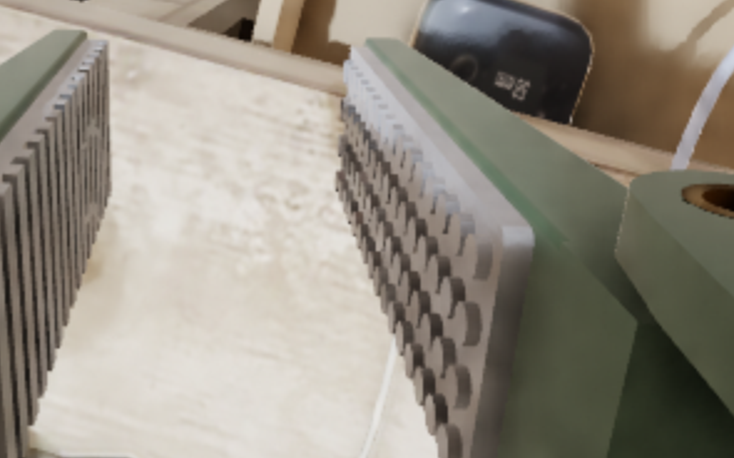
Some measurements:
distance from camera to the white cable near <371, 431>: 12.3 in
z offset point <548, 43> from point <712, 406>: 13.3 in
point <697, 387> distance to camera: 1.8 in
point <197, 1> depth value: 14.1 in
